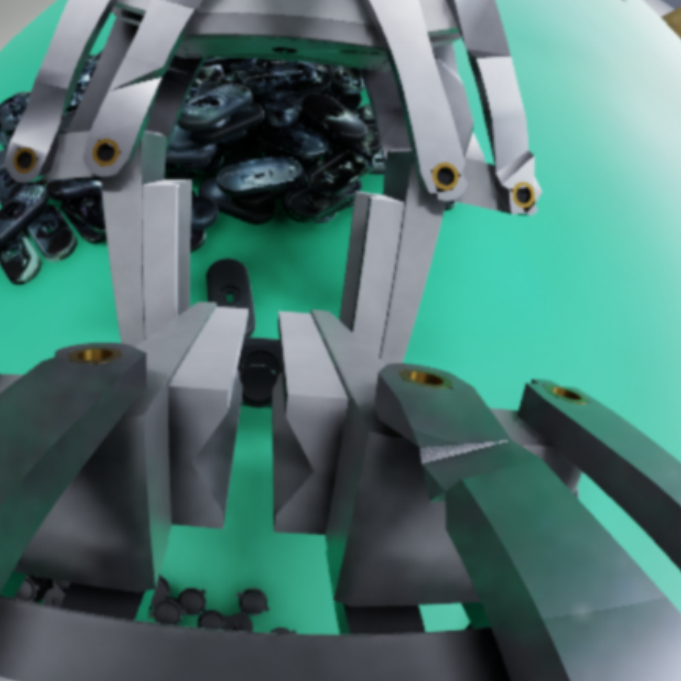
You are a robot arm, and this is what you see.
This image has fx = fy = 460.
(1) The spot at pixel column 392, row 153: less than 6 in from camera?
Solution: Yes
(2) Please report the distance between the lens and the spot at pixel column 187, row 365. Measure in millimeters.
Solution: 61 mm
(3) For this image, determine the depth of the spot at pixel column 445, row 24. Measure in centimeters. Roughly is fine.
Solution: 8 cm
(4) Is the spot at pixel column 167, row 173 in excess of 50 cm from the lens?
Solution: No
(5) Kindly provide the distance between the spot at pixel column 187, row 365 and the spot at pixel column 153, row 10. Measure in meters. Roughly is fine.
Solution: 0.07 m
